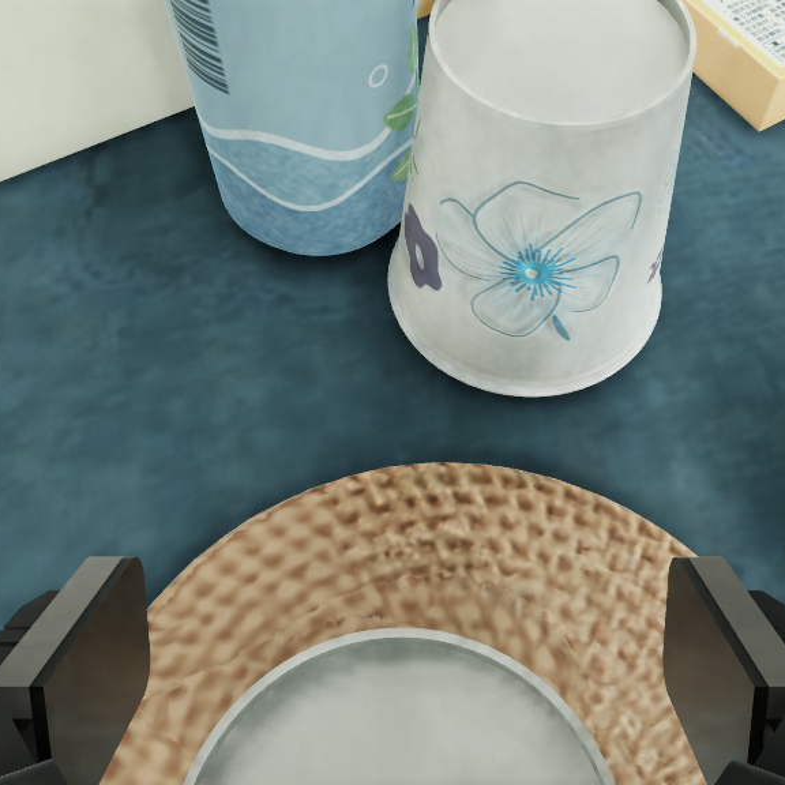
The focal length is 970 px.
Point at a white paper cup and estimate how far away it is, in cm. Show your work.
Position in the image: (537, 224)
Edge pixels: (409, 172), (670, 208)
Size in the image = sqrt((670 - 409)^2 + (208 - 172)^2) = 263 px
Physical size ≈ 5.8 cm
Distance from the camera = focal length * physical size / size in the image = 970 * 5.8 / 263 = 21.4 cm
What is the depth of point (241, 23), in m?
0.197
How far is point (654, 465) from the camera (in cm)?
23.5
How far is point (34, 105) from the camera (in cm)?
26.4
